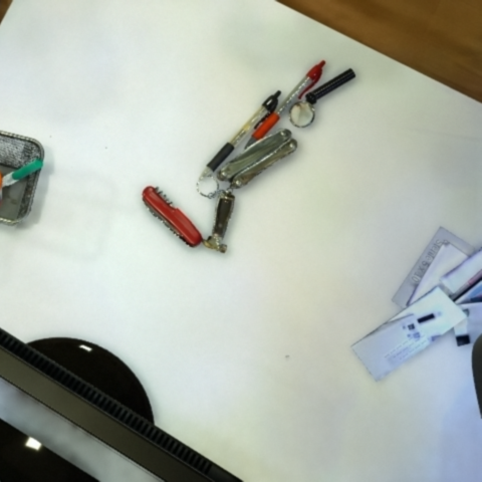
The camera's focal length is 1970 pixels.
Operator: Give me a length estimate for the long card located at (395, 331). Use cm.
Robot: 13 cm
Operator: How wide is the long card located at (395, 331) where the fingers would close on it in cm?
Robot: 5 cm
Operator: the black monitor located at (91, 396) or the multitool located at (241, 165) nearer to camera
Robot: the black monitor
